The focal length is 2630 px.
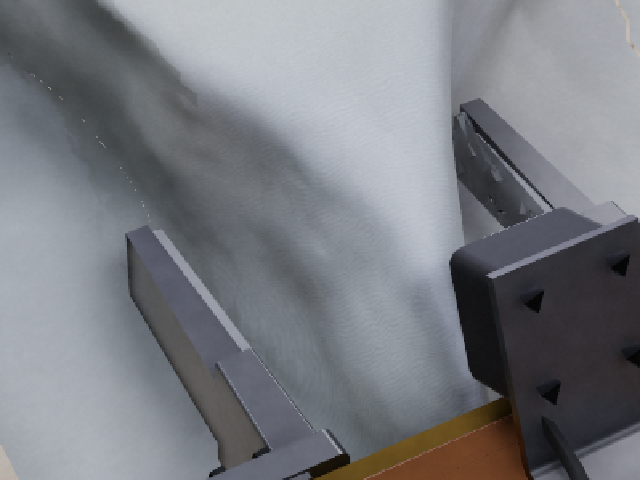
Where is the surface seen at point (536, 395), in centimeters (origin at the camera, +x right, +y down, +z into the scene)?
(3.4, 2.4, 40.9)

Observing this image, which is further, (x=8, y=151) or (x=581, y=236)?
(x=8, y=151)

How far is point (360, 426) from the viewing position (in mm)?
466

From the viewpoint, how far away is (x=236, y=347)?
45.4 cm

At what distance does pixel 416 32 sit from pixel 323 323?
0.06 meters

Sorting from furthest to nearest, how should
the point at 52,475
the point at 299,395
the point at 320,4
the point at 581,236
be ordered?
the point at 52,475
the point at 299,395
the point at 320,4
the point at 581,236

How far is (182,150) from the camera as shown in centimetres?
45.8

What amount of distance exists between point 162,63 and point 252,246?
0.04 meters

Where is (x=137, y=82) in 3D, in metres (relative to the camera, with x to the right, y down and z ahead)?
(-0.032, -0.027, 0.456)

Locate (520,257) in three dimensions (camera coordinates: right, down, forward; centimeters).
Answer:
(3.1, 0.3, 40.8)

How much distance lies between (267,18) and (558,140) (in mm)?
106

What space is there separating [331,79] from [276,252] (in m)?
0.04

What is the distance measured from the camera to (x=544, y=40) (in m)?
0.53

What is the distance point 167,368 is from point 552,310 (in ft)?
0.38

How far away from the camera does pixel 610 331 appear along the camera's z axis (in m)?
0.41

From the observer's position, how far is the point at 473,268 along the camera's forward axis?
1.345 ft

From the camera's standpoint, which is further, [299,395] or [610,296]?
[299,395]

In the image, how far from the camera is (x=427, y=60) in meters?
0.45

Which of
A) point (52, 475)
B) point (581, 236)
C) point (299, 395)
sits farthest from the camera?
point (52, 475)

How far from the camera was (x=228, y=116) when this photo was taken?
0.44 m

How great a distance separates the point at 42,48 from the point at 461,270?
0.342 ft

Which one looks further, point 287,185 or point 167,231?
point 167,231

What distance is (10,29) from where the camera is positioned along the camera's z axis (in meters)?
0.48
